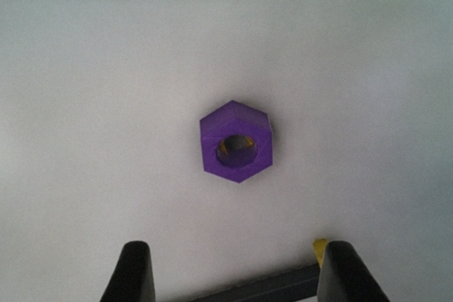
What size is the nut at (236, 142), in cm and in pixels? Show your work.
Real span ~ 2.7 cm
Edge pixels: (234, 100), (238, 183)
Apparent span = sqrt((238 - 234)**2 + (183 - 100)**2) = 83 px
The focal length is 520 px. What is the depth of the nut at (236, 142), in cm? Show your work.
Distance = focal length * real span / apparent span = 520 * 2.7 / 83 = 16.9 cm
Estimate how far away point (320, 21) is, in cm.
15.1
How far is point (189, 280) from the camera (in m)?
0.21
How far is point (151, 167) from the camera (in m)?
0.18
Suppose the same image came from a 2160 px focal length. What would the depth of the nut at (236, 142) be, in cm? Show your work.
Distance = focal length * real span / apparent span = 2160 * 2.7 / 83 = 70.3 cm
